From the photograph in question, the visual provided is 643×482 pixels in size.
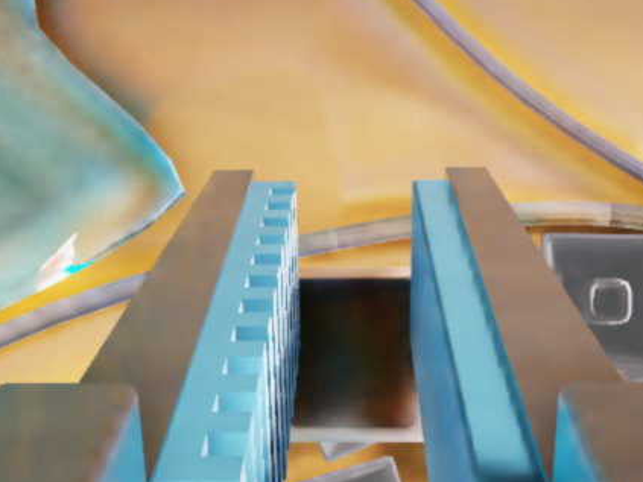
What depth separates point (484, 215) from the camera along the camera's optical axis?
7.5cm

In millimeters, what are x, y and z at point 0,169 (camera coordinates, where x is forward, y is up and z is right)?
(141, 10, -46)

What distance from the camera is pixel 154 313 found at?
0.193 feet

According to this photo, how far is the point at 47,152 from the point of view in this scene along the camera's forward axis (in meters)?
0.14

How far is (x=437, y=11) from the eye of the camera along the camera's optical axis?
0.14 m

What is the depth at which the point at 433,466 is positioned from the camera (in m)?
0.07

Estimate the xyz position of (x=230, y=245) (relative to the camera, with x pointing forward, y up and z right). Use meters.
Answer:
(0.071, 0.000, -0.007)

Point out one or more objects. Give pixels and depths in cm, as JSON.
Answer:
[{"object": "cable", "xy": [41, 317], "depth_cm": 14.1}]

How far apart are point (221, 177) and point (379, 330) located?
21mm

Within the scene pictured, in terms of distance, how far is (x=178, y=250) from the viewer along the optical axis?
0.227 feet

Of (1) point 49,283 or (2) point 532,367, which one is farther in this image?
(1) point 49,283

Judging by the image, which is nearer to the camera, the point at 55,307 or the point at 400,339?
the point at 400,339

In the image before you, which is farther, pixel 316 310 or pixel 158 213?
pixel 158 213

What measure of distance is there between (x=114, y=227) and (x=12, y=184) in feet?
0.05

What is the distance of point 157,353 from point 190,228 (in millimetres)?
21

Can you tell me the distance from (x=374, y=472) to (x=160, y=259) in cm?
7.8

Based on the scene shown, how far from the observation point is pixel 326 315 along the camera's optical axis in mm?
93

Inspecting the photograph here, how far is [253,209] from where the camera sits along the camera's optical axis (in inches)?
3.11
